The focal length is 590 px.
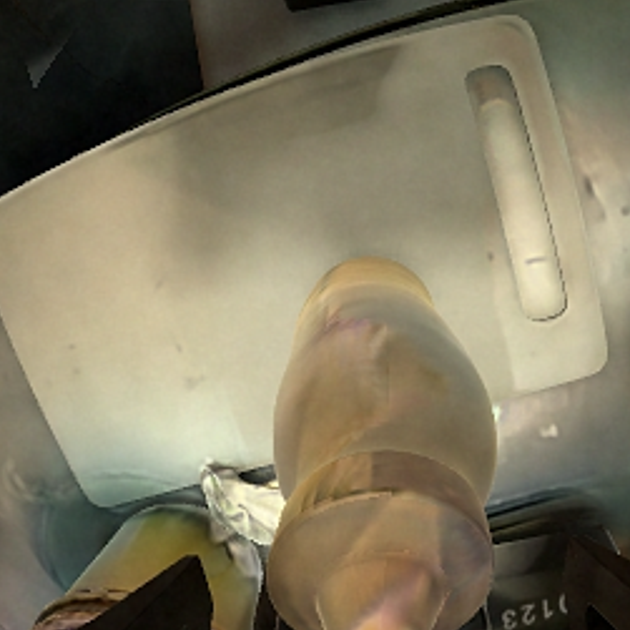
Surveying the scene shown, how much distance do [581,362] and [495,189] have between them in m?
0.107

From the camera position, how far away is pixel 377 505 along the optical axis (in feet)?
0.311

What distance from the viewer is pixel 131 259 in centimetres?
30.6

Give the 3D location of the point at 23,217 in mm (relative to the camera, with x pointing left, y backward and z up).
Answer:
(164, -304, 59)

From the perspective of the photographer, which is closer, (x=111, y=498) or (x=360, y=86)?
(x=360, y=86)

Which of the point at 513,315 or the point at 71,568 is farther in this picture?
the point at 71,568

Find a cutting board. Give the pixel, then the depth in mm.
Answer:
(176, 357), 317 mm

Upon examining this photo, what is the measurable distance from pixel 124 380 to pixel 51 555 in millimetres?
161

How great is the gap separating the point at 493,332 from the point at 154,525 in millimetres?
220

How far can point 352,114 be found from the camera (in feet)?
0.919

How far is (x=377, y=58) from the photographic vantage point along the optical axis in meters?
0.273

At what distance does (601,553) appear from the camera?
87mm

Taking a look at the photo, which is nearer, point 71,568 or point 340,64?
point 340,64

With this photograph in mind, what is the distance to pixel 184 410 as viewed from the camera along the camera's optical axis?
1.065 ft

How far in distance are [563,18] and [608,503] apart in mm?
293

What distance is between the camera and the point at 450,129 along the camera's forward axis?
0.278m

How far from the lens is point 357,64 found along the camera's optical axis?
274 mm

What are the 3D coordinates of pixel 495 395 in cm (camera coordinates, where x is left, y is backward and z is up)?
(-9.9, -31.0, -4.3)
